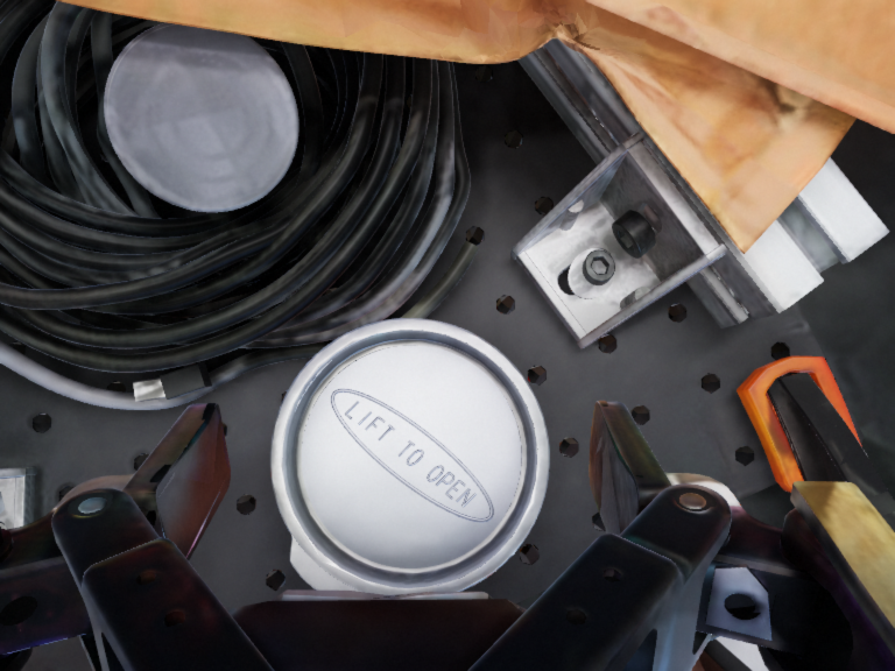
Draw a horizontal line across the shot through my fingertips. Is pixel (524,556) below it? yes
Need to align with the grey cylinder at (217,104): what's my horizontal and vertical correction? left by 5cm and up by 7cm
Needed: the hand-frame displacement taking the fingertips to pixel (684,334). right by 9cm, up by 0cm and forward by 5cm
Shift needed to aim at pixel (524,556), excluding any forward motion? right by 3cm and down by 7cm
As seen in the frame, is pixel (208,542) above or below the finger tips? below
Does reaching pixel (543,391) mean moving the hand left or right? right
